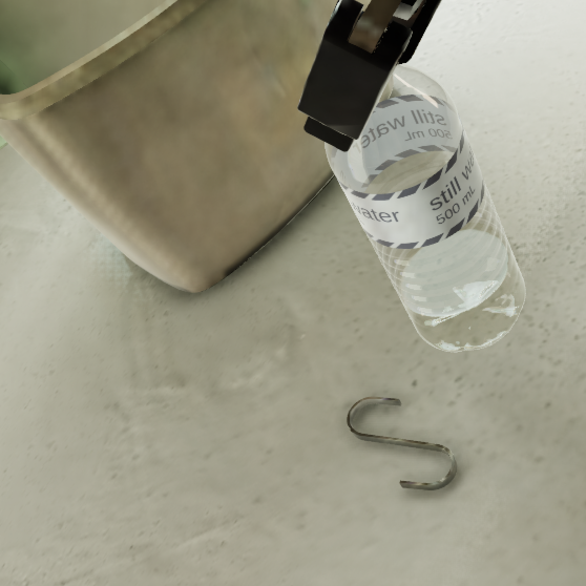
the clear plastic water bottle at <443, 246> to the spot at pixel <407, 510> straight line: 13.3 centimeters
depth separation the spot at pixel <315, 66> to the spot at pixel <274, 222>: 32.4 centimeters
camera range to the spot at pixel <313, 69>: 44.8 centimeters
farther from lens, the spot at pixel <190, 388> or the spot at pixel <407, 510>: the spot at pixel <190, 388>
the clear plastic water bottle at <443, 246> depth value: 59.5 centimeters
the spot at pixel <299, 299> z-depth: 73.9 centimeters
